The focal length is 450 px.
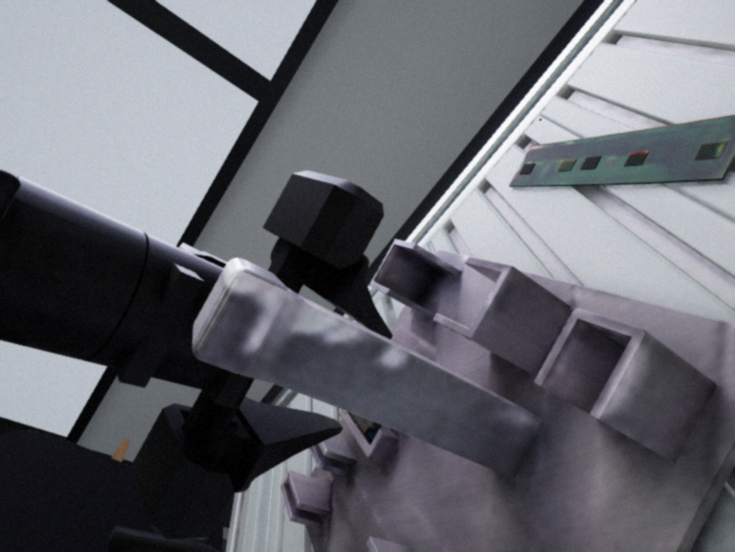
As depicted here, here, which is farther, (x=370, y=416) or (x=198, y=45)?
(x=198, y=45)

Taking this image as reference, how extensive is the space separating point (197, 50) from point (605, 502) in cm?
212.9

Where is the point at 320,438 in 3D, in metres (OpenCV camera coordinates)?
(-0.028, 0.094, 0.265)

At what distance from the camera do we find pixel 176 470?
20.8 centimetres

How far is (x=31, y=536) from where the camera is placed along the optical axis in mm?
1067

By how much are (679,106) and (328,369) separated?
209 millimetres

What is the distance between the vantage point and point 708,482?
134mm

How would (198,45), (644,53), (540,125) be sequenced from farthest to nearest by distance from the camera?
(198,45) → (540,125) → (644,53)

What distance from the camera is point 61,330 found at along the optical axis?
159 mm

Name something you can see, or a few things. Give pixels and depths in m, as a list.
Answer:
- memory module (576, 166): 0.257 m

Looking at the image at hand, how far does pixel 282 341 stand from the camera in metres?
0.143

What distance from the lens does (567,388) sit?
155 mm

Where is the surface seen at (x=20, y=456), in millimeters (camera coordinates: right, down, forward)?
(-895, 465, 1173)

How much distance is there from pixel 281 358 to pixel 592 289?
0.140 metres

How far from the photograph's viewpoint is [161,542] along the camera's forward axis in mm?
1207

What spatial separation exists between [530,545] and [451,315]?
13.4 cm

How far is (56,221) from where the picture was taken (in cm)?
15.6

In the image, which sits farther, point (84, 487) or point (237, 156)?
point (237, 156)
